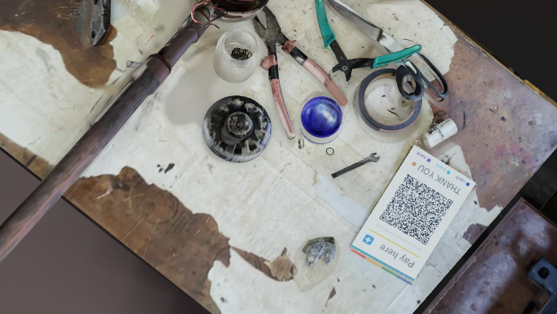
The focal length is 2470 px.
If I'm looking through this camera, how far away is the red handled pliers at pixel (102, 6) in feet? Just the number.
14.5

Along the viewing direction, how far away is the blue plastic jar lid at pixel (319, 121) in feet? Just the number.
14.5

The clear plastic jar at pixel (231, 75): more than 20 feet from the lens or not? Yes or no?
No

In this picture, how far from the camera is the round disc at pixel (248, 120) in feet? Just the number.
14.4

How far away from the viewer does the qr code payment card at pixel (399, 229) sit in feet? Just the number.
14.4

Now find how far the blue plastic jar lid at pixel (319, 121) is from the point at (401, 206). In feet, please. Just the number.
0.7

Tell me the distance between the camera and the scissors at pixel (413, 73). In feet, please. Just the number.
14.6

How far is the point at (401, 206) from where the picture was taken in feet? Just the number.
14.4

